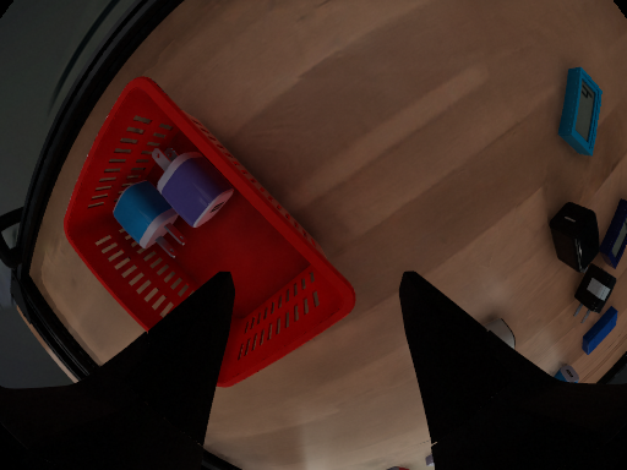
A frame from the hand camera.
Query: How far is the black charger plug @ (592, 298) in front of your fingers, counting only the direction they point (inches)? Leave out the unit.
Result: 0.8
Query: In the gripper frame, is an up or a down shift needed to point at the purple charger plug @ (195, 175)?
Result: up
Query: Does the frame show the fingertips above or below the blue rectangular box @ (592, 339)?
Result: Above
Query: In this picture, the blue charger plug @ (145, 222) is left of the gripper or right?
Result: left
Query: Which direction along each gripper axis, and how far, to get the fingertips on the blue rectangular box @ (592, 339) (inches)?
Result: 12.9 to the right, 5.2 down, 0.5 forward
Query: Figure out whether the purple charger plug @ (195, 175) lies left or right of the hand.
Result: left
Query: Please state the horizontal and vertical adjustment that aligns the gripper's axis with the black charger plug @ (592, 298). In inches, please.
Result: 9.8 to the right, 2.3 down
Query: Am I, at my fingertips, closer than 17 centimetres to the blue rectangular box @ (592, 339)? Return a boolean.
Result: False
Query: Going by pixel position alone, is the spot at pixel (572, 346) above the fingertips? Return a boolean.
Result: False
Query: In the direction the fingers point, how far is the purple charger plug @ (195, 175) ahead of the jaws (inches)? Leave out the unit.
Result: 2.1
